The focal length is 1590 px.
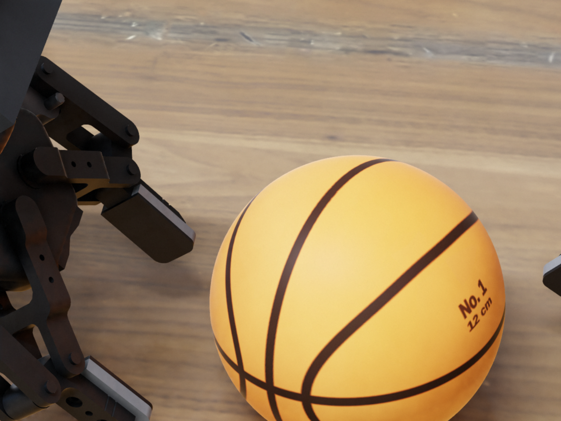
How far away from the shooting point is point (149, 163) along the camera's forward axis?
0.772 meters

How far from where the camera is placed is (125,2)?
0.854 meters

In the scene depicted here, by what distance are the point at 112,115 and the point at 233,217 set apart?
10.5cm

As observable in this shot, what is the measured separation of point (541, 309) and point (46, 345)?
23.3 centimetres

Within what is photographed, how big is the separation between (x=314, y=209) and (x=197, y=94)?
8.89 inches

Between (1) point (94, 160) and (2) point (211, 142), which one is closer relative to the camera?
(1) point (94, 160)

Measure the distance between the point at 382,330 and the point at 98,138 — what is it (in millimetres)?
165

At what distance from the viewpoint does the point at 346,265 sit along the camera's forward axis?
0.578m

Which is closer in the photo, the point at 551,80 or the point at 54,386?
the point at 54,386

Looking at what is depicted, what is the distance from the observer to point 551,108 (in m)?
0.789

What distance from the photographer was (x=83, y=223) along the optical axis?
2.450ft

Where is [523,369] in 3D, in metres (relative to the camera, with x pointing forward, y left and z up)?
(0.682, -0.104, -0.068)

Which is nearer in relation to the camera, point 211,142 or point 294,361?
point 294,361

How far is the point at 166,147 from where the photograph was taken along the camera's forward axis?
0.779 meters

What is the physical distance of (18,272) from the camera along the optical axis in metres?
0.590

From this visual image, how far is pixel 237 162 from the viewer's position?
770 millimetres

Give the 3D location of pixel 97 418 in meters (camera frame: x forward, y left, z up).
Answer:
(0.605, 0.070, -0.079)
